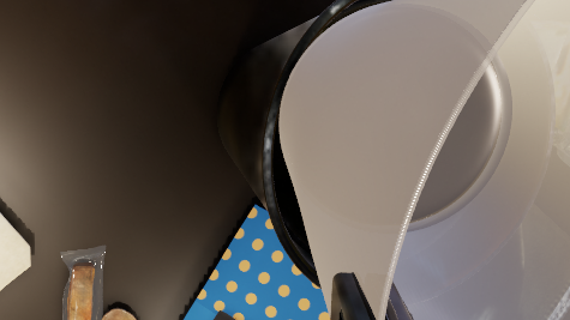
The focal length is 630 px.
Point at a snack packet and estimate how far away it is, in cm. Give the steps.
Position in the image: (90, 285)
Edges: (62, 310), (102, 311)
Apparent span = √((102 − 62)² + (311 − 310)²) = 40 px
Real span ≈ 4.5 cm
Distance from the camera = focal length × real span ÷ apparent span = 630 × 4.5 ÷ 40 = 70.9 cm
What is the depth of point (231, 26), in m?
0.708
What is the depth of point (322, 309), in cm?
70.6
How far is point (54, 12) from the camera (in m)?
0.638
